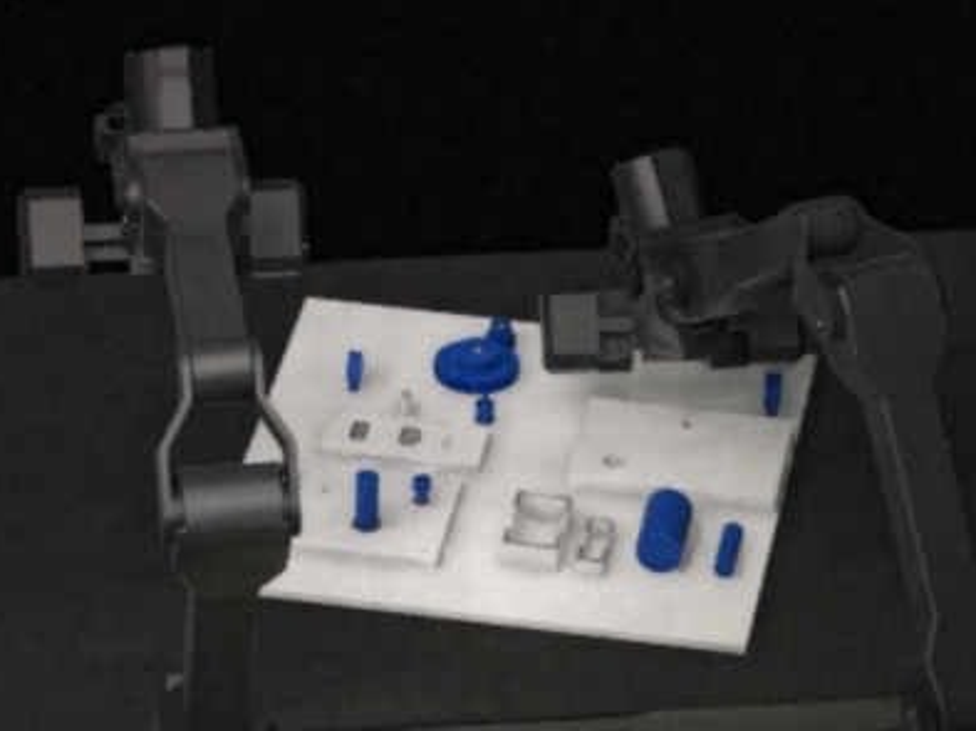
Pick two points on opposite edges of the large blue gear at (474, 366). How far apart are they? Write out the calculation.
Real size ~ 6.2 cm
Endpoints: (434, 366), (519, 366)
Apparent size = 519 - 434 = 85 px
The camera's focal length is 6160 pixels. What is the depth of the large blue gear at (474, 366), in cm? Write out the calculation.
Depth = focal length * real size / apparent size = 6160 * 6.2 / 85 = 449.3 cm
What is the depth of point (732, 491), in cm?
435.8
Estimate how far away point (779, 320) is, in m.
4.381
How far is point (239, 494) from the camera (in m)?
3.673
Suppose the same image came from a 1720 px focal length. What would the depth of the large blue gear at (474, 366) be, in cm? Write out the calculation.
Depth = focal length * real size / apparent size = 1720 * 6.2 / 85 = 125.5 cm
